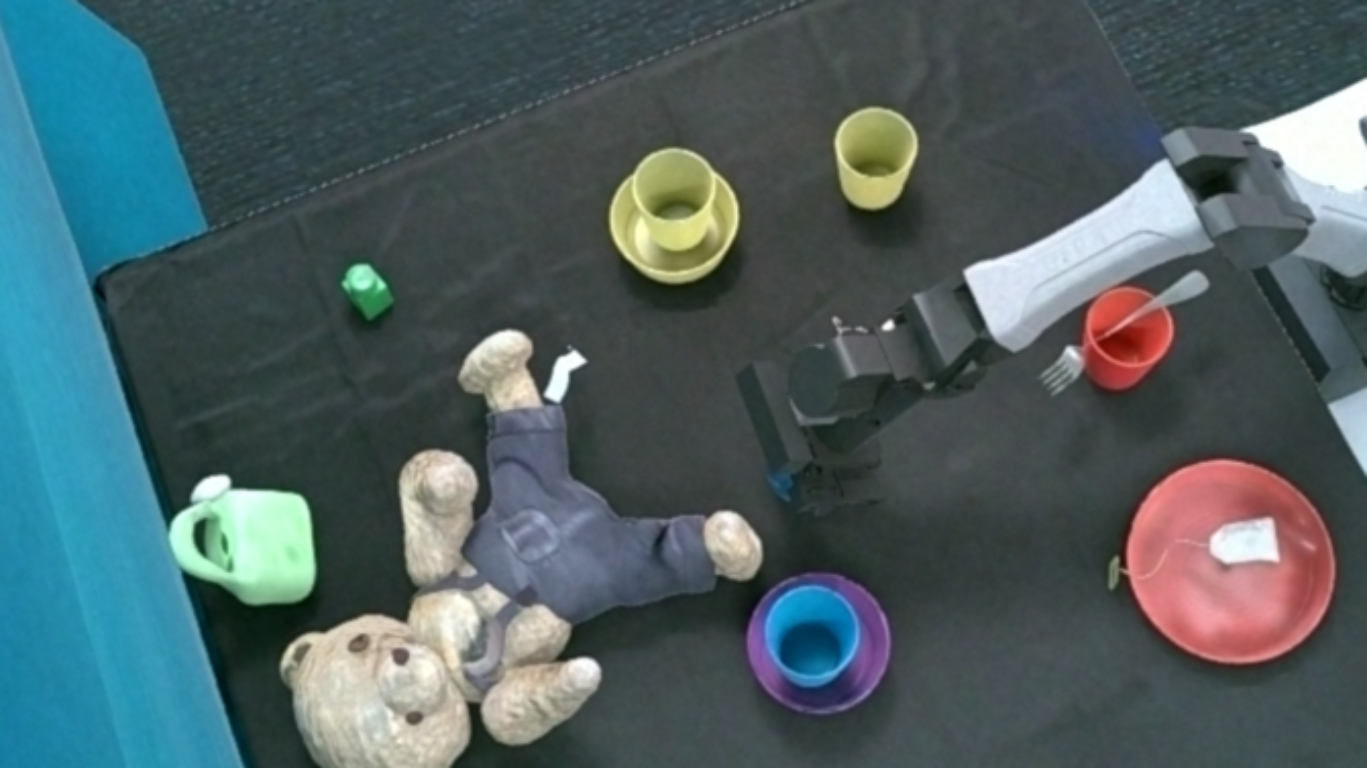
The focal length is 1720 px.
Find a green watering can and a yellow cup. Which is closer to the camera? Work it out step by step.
Green watering can: at (241, 555), depth ~ 142.2 cm
Yellow cup: at (877, 155), depth ~ 167.9 cm
Depths: 142.2 < 167.9
Closer to the camera: green watering can
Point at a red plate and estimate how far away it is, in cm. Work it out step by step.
Position in the image: (1258, 616)
Opposite edges: (1155, 488), (1304, 637)
Apparent size = sqrt((1304 - 1155)**2 + (637 - 488)**2) = 211 px
True size ~ 17.9 cm
Depth = focal length * true size / apparent size = 1720 * 17.9 / 211 = 145.9 cm
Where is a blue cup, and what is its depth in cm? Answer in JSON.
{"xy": [805, 650], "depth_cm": 148.3}
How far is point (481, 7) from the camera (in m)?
2.42
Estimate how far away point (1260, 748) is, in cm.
146.5
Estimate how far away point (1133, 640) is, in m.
1.50
